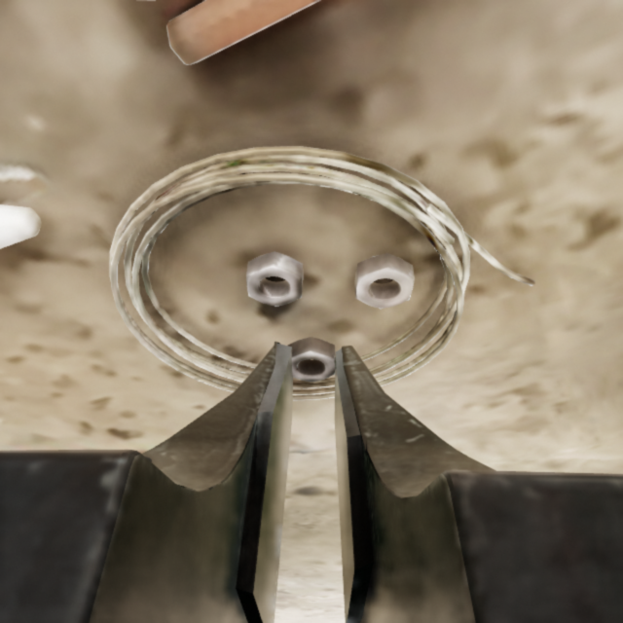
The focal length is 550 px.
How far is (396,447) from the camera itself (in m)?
0.081

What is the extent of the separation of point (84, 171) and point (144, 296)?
0.040 metres

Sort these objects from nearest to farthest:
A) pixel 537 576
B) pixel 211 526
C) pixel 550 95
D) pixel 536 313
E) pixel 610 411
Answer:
pixel 537 576 < pixel 211 526 < pixel 550 95 < pixel 536 313 < pixel 610 411

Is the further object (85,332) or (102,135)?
(85,332)

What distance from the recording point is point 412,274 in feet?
0.431

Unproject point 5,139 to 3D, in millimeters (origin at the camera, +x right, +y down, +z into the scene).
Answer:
(-61, -34, 110)

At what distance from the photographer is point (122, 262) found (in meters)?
0.137

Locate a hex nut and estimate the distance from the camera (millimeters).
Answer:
(281, 296), 137 millimeters

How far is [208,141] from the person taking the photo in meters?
0.109

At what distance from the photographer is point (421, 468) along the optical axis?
7.1 cm

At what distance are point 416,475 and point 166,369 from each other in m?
0.122

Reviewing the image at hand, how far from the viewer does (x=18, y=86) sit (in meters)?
0.101

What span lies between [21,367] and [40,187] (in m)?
0.080

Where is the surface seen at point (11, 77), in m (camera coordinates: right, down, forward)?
(-0.055, -0.043, 0.099)

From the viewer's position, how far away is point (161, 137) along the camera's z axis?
10.9cm

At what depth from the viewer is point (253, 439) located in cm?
9.1

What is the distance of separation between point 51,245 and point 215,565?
0.099 m

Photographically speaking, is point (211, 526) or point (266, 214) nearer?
point (211, 526)
